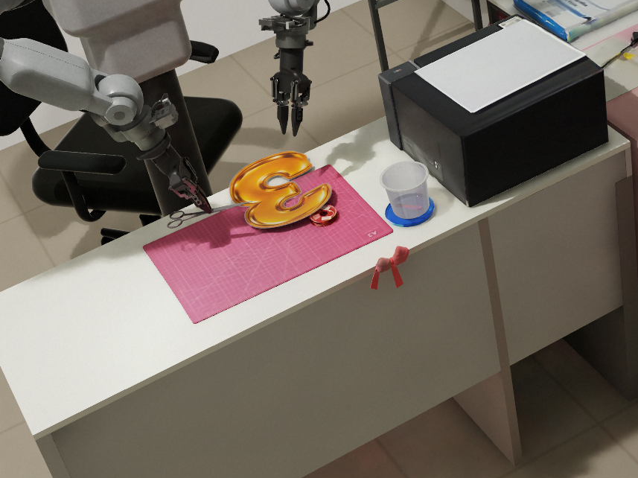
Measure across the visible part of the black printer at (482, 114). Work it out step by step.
Physical size ~ 46.1 cm
Edges: (402, 150), (597, 64)
Size in pixels = sqrt((597 - 402)**2 + (150 - 64)**2) = 213 px
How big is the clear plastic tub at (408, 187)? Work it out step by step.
Physical size ~ 12.1 cm
Edges: (403, 160), (405, 218)
Size in pixels = sqrt((405 - 403)**2 + (218 - 160)**2) = 58 px
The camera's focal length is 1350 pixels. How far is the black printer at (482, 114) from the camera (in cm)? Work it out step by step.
Depth = focal length * physical size / size in pixels = 1350 * 46.1 / 213 = 292.2 cm
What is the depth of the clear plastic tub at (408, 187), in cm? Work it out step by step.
Depth = focal length * physical size / size in pixels = 1350 * 12.1 / 58 = 281.6 cm
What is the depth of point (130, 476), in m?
2.641
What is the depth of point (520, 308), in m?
2.966
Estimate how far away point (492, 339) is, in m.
2.971
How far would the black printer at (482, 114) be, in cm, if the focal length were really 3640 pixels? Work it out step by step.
Depth = focal length * physical size / size in pixels = 3640 * 46.1 / 213 = 787.8 cm
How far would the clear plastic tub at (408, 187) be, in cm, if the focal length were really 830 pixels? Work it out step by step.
Depth = focal length * physical size / size in pixels = 830 * 12.1 / 58 = 173.2 cm
